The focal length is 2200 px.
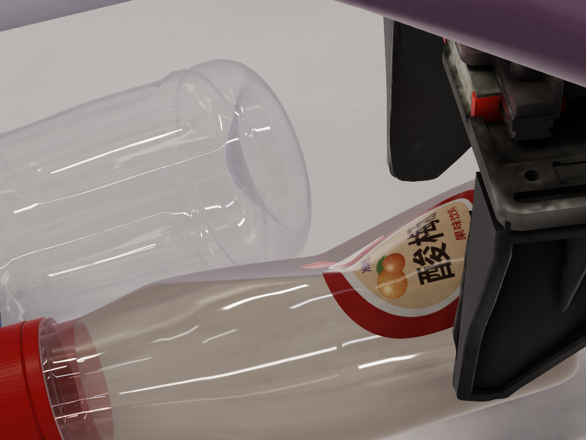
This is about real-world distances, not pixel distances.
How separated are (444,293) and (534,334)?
3.0 cm

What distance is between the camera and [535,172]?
0.465 meters

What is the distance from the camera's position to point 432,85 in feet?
1.856

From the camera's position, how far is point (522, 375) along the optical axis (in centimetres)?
52.4

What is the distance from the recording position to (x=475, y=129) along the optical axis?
474 mm

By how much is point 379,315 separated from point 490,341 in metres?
0.032

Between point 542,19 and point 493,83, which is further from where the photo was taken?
point 493,83

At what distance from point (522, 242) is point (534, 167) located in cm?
1.6

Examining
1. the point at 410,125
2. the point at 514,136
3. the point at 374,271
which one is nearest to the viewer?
the point at 514,136

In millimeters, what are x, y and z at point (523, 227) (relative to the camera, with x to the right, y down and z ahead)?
(48, 1, 458)

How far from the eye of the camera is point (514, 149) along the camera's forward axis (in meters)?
0.473

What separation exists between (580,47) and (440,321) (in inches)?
16.82

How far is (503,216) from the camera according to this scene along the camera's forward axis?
45.8 centimetres

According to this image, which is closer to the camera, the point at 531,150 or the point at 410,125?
the point at 531,150

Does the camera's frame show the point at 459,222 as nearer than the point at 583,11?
No

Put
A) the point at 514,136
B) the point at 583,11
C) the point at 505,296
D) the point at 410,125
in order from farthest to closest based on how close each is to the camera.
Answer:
1. the point at 410,125
2. the point at 505,296
3. the point at 514,136
4. the point at 583,11

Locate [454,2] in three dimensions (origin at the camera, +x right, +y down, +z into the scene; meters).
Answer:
(0.008, -0.011, 0.112)

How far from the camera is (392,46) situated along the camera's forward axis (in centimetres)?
55.5

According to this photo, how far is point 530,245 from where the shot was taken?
49.1cm

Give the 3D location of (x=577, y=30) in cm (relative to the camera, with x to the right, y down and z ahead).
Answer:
(1.4, -0.9, 11.0)

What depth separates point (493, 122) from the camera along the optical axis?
0.479 metres
